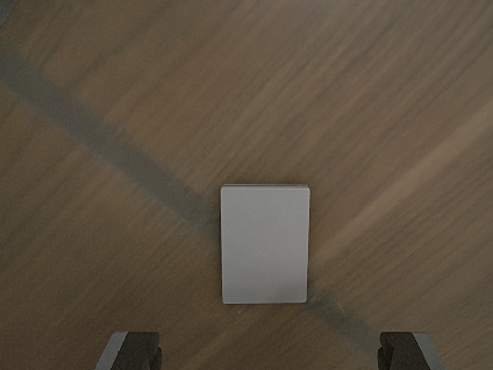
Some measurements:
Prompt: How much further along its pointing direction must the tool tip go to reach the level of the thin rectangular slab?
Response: Approximately 8.1 cm.

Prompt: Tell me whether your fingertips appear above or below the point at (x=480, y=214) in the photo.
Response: Below.

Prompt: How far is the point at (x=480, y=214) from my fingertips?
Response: Approximately 15.5 cm.

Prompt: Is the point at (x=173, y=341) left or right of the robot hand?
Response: Left.

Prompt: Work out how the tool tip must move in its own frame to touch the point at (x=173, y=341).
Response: Left by 6.7 cm; down by 10.1 cm; forward by 8.8 cm.

